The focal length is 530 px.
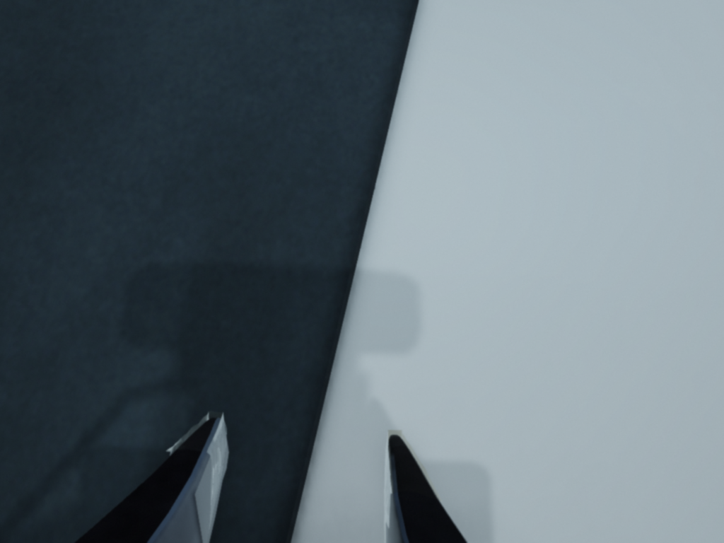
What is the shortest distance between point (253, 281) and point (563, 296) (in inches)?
3.69

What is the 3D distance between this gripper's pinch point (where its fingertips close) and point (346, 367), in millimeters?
48

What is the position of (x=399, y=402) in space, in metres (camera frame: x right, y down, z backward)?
(0.011, 0.038, -0.150)

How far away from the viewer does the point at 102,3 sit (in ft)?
0.57

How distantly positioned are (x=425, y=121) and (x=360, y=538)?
0.13 m

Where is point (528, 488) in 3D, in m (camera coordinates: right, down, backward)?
(0.046, 0.060, -0.146)

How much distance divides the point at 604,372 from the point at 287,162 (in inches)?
4.51

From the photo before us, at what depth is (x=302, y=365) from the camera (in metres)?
0.15

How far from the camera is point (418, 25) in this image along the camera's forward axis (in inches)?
7.26

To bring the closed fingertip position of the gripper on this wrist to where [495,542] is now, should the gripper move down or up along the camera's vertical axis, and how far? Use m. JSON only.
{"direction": "down", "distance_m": 0.039}

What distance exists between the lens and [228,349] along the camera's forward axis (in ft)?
0.48

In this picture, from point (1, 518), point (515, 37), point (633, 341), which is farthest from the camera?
point (515, 37)

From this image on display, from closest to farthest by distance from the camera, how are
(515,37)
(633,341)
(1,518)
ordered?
(1,518) → (633,341) → (515,37)

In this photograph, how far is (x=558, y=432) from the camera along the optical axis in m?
0.15

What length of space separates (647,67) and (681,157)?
0.115ft

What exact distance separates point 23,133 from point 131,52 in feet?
0.14

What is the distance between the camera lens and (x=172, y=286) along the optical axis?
15.1cm

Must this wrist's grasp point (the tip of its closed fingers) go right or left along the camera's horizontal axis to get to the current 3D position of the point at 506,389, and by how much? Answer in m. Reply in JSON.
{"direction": "right", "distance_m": 0.054}

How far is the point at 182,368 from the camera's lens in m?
0.14

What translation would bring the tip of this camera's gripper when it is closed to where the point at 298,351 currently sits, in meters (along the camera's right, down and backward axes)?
(-0.006, -0.011, -0.042)

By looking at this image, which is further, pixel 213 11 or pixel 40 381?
pixel 213 11

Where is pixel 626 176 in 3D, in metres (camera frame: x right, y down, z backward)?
(0.087, -0.031, -0.173)

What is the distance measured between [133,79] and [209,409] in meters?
0.11

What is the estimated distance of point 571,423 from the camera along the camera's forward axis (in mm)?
151

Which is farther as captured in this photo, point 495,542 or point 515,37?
point 515,37

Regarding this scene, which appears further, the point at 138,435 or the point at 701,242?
the point at 701,242

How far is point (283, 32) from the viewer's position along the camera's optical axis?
0.17 meters
